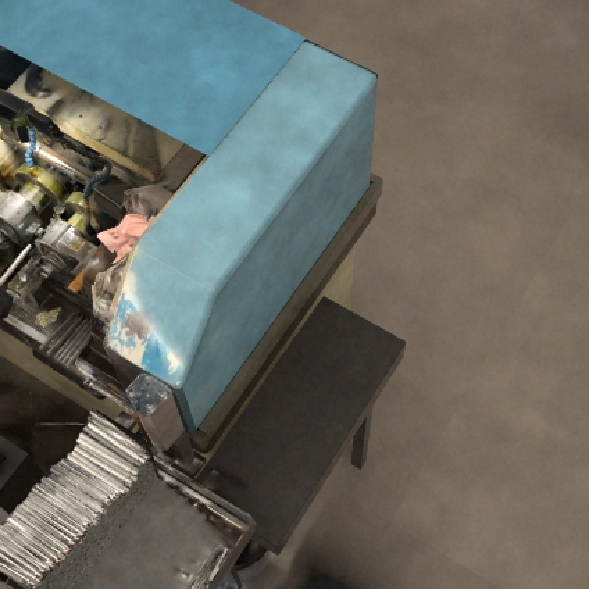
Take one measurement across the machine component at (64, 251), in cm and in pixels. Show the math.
Physical size ≈ 15.4 cm
Endpoints: (45, 273), (84, 229)
Apparent size = sqrt((84 - 45)^2 + (273 - 229)^2) = 59 px
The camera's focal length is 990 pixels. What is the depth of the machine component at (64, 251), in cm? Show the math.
Depth = focal length * physical size / apparent size = 990 * 15.4 / 59 = 258.4 cm
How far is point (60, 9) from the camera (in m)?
2.553
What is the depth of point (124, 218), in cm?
240.0
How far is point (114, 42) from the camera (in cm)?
250.2
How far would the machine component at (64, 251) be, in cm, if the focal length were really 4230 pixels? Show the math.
Depth = focal length * physical size / apparent size = 4230 * 15.4 / 59 = 1104.1 cm
